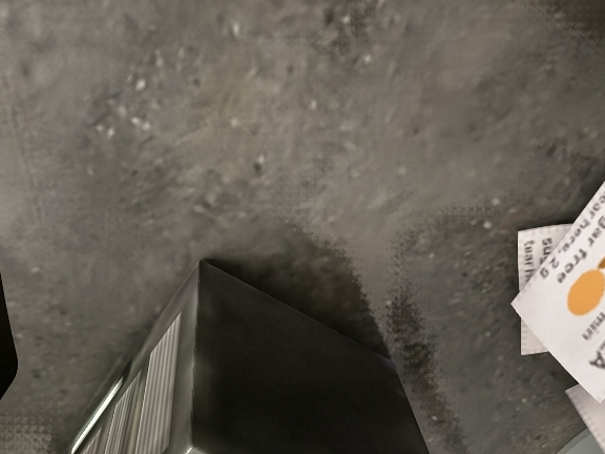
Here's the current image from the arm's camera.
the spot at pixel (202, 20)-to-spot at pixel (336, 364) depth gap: 1 in
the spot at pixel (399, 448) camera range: 8 in
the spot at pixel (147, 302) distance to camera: 9 in
